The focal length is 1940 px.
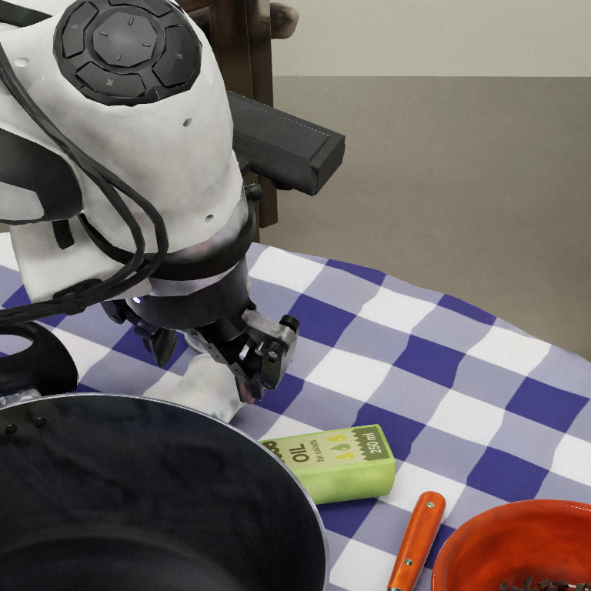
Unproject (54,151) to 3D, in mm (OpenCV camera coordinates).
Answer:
(-120, -72, 963)

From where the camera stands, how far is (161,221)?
95.4cm

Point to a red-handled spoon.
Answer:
(434,506)

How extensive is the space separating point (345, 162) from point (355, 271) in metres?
1.443

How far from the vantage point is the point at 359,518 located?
3.991ft

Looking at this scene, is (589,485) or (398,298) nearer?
(589,485)

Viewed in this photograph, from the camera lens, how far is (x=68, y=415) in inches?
44.40

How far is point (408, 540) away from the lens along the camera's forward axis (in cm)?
118.7

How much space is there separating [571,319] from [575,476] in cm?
135.4

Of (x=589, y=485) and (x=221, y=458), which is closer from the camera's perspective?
(x=221, y=458)

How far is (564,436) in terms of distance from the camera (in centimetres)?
129.6

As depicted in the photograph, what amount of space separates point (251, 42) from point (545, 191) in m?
0.754

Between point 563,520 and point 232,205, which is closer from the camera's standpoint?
point 232,205

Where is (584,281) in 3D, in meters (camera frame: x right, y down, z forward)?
(0.399, -0.020, 2.676)

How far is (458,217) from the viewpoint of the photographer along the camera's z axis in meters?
2.764

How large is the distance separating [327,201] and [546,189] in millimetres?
333

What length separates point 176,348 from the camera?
1327mm

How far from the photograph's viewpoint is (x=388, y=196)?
2.787 m
